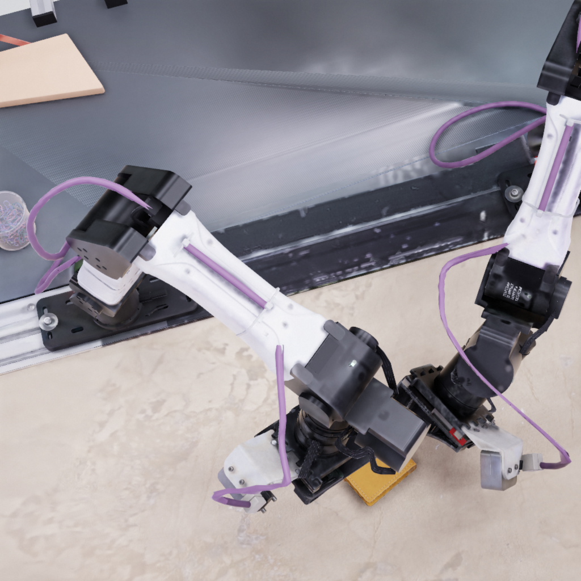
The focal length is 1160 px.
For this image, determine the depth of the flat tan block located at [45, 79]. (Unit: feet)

5.3

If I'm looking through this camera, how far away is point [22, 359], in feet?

4.8

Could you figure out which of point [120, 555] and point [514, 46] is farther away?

point [514, 46]

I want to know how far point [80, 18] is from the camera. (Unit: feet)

5.4

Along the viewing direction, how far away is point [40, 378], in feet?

4.8

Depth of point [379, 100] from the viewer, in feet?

5.1

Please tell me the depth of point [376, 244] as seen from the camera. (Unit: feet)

4.8

